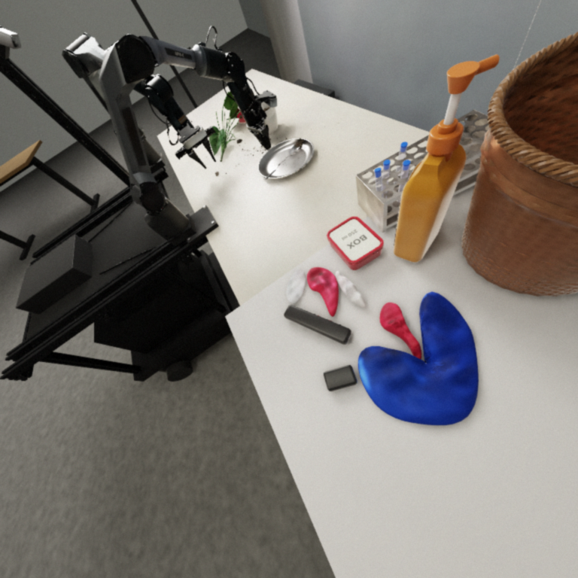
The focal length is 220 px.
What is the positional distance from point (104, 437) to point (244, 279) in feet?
5.281

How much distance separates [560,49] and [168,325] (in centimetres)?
139.5

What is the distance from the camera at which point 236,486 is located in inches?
40.16

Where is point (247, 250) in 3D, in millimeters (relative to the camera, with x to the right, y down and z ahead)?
(-120, -112, 627)

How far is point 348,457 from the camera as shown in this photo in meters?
0.336

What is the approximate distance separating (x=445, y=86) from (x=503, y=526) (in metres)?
1.187

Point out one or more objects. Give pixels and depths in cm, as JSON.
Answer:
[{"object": "green plant", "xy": [219, 136], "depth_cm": 92.8}, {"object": "silver metal plate", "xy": [278, 151], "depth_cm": 79.6}, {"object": "orange pump bottle", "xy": [442, 141], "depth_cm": 26.6}]

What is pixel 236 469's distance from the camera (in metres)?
1.052

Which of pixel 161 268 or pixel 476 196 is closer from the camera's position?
pixel 476 196

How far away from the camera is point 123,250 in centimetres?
88.0

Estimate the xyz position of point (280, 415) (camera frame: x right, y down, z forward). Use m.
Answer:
(-0.016, 0.228, 0.394)

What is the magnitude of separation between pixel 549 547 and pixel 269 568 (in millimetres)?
1087

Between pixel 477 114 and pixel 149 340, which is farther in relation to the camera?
pixel 149 340

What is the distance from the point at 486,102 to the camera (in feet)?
2.338

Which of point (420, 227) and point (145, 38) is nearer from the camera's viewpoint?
point (420, 227)

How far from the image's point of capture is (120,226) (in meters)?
0.978

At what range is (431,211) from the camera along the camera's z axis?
0.321 m

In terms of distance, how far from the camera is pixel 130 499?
1146 mm
